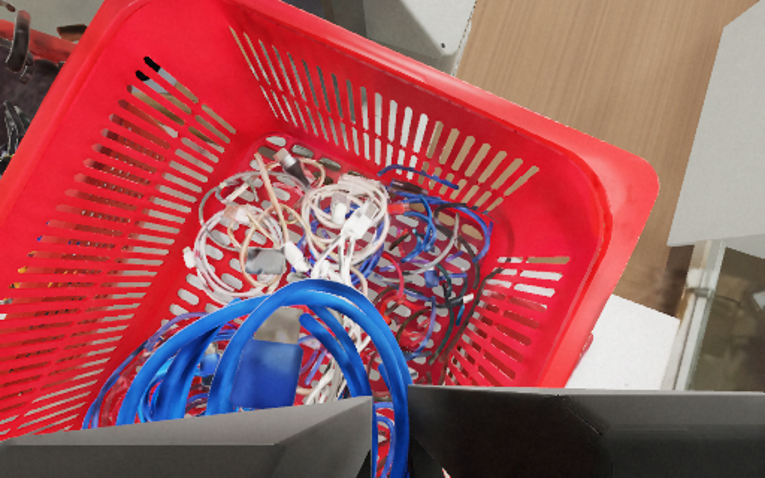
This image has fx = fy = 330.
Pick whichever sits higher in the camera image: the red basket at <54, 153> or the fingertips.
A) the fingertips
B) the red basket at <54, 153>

B) the red basket at <54, 153>

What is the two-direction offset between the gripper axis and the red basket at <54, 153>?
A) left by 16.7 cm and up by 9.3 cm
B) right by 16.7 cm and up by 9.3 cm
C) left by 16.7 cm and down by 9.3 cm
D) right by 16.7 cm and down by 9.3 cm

A) left by 16.7 cm and up by 9.3 cm

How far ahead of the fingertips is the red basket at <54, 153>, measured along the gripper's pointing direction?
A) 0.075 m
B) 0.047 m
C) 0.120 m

A) 0.075 m

